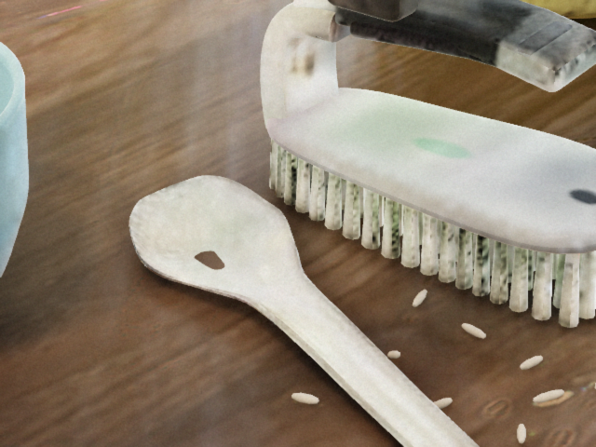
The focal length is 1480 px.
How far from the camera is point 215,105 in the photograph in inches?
17.53

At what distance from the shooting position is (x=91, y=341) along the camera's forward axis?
0.341m

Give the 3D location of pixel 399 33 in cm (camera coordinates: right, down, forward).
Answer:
(2.4, -4.4, 34.3)

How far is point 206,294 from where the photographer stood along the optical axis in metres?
0.356

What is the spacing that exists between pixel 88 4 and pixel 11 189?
205mm

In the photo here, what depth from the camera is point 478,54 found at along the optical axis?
330mm

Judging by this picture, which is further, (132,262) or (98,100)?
(98,100)

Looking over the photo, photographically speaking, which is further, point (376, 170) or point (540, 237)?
point (376, 170)

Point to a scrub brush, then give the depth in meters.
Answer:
[465,211], 0.340 meters

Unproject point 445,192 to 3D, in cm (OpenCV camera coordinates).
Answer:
(3.5, -0.7, 34.7)

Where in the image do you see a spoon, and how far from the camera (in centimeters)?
(252, 225), 37.6 centimeters

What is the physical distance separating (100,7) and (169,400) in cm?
22.8

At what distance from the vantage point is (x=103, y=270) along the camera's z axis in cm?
36.7

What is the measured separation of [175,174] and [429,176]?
3.38 inches

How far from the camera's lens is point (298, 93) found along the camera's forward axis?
1.256ft

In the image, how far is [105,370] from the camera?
1.085 ft

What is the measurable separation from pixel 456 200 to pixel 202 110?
0.123 meters

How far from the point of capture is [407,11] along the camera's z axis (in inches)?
12.38
